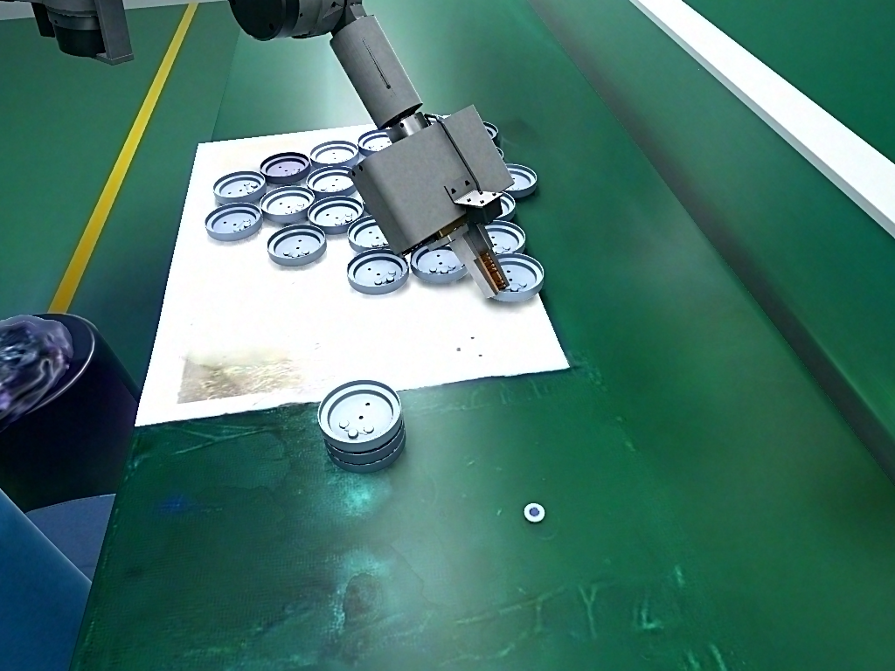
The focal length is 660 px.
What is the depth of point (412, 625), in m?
0.423
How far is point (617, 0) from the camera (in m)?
1.338
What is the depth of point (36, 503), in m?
1.162
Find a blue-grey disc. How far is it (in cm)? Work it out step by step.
Location: (350, 409)
Opposite edges: (317, 415), (401, 415)
Apparent size = 401 - 317 = 84 px
Actual size ≈ 6.6 cm
Depth = focal length × actual size / apparent size = 660 × 6.6 / 84 = 51.9 cm
